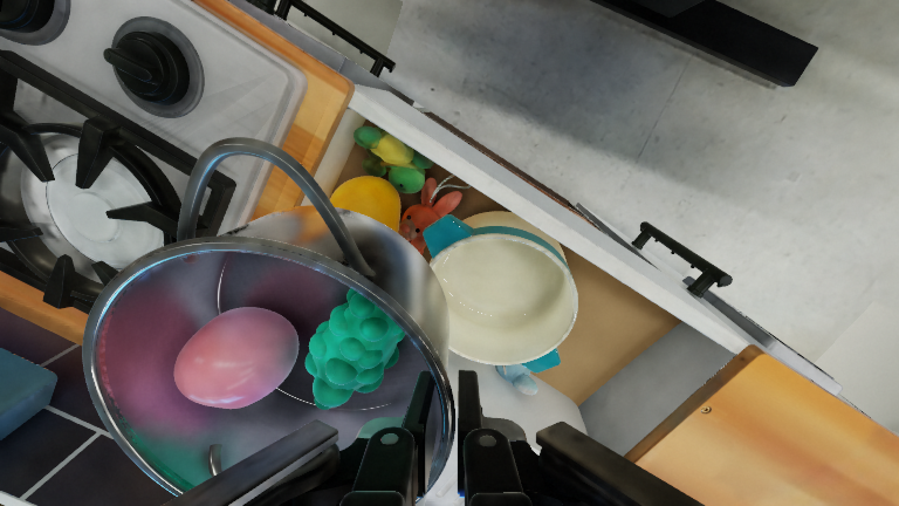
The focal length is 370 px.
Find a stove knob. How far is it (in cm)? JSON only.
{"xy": [136, 56], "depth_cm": 18.9}
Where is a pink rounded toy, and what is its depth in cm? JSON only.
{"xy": [240, 363], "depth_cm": 14.4}
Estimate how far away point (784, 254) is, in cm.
81.8
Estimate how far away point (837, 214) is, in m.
0.782
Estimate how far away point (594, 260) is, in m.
0.257
